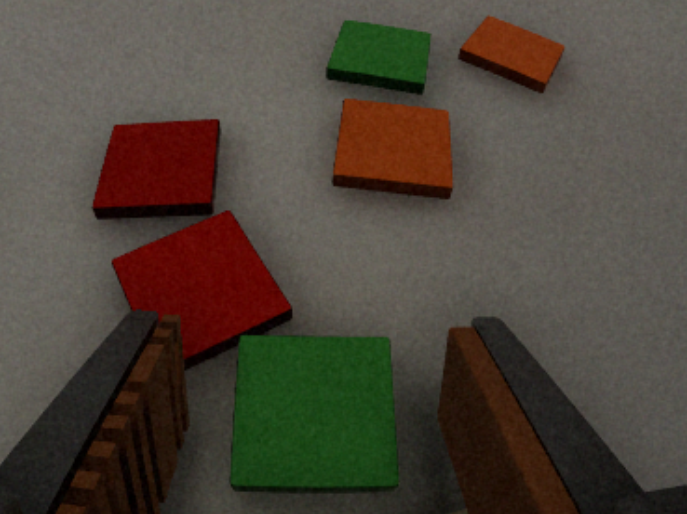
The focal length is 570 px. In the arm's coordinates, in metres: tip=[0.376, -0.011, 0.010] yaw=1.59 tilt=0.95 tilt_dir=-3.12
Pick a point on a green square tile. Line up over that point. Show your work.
Green square tile: pixel (287, 425)
Spot straight below the gripper: (312, 416)
Gap right in the image ~ -0.004 m
Gap up in the image ~ -0.002 m
Image right, in the arm's axes = (cos(yaw), sin(yaw)) = (cos(1.59), sin(1.59)) = (-0.019, 1.000)
Image up, in the arm's axes = (-sin(yaw), cos(yaw)) = (-1.000, -0.019)
Move = gap right * image right + gap up * image up = -0.004 * (-0.019, 1.000) + (-0.002) * (-1.000, -0.019) = (0.002, -0.004) m
Target = tip + move = (0.376, -0.011) + (0.002, -0.004) = (0.378, -0.015) m
Length of the move = sqrt(0.002**2 + (-0.004)**2) = 0.004 m
Already lined up (within 0.02 m)? 0.004 < 0.02, so yes
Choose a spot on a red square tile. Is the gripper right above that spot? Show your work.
Red square tile: pixel (226, 298)
Spot straight below the gripper: (312, 416)
Gap right in the image ~ -0.015 m
Gap up in the image ~ 0.020 m
Image right, in the arm's axes = (cos(yaw), sin(yaw)) = (cos(1.59), sin(1.59)) = (-0.019, 1.000)
Image up, in the arm's axes = (-sin(yaw), cos(yaw)) = (-1.000, -0.019)
Move = gap right * image right + gap up * image up = -0.015 * (-0.019, 1.000) + 0.020 * (-1.000, -0.019) = (-0.020, -0.015) m
Target = tip + move = (0.376, -0.011) + (-0.020, -0.015) = (0.356, -0.026) m
Length of the move = sqrt((-0.020)**2 + (-0.015)**2) = 0.025 m
Lined up (within 0.02 m)? 0.025 >= 0.02, so no
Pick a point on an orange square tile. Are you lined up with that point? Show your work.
Orange square tile: pixel (390, 133)
Spot straight below the gripper: (312, 416)
Gap right in the image ~ 0.016 m
Gap up in the image ~ 0.064 m
Image right, in the arm's axes = (cos(yaw), sin(yaw)) = (cos(1.59), sin(1.59)) = (-0.019, 1.000)
Image up, in the arm's axes = (-sin(yaw), cos(yaw)) = (-1.000, -0.019)
Move = gap right * image right + gap up * image up = 0.016 * (-0.019, 1.000) + 0.064 * (-1.000, -0.019) = (-0.064, 0.015) m
Target = tip + move = (0.376, -0.011) + (-0.064, 0.015) = (0.312, 0.004) m
Length of the move = sqrt((-0.064)**2 + 0.015**2) = 0.066 m
Lined up (within 0.02 m)? 0.066 >= 0.02, so no
